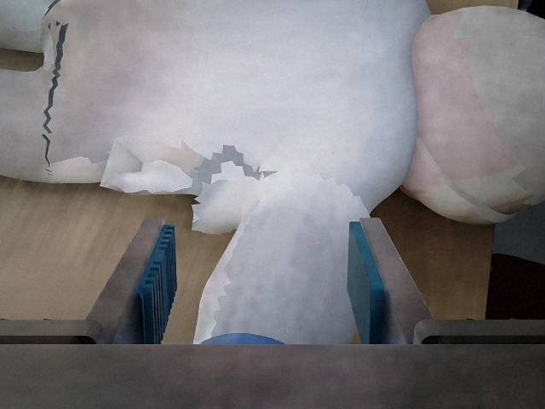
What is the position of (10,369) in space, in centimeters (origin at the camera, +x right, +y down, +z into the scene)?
(-3.9, 2.5, 10.9)

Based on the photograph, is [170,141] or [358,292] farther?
[170,141]

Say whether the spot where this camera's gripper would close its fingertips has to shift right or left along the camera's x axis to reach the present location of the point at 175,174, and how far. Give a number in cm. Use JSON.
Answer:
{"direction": "left", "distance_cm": 4.7}

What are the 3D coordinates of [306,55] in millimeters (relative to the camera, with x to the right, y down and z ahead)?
(17, -74, 360)

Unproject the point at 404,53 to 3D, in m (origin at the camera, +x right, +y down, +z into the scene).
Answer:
(0.069, -0.078, 0.376)

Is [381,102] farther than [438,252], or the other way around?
[438,252]

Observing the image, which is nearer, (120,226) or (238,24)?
(238,24)

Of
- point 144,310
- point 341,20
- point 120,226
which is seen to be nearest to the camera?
point 144,310

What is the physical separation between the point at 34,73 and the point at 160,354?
322mm

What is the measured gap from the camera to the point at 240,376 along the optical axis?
10.8 cm

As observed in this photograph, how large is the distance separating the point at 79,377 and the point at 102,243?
316 millimetres

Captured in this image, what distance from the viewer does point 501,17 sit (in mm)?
376

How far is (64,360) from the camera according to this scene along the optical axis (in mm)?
112

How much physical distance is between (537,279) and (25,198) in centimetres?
72.4

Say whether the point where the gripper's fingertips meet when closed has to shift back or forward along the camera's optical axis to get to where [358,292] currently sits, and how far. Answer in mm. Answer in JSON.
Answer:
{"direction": "back", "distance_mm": 25}

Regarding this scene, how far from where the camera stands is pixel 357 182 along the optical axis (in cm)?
35.7

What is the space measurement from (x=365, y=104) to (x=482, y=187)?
0.079m

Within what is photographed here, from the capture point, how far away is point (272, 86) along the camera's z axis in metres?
0.356

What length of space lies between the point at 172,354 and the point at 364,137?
9.97 inches

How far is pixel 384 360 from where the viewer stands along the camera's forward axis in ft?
0.368

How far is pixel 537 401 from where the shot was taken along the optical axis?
0.333ft

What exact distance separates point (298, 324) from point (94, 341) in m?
0.171

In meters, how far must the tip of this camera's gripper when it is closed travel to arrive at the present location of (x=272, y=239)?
0.104

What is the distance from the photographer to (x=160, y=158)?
1.241 feet

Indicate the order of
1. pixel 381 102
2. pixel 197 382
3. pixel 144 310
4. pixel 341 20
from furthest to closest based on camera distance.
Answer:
pixel 341 20, pixel 381 102, pixel 144 310, pixel 197 382

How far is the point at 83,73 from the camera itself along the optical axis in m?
0.375

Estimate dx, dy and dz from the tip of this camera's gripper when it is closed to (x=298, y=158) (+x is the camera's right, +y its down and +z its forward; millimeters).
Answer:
(16, -37, 140)
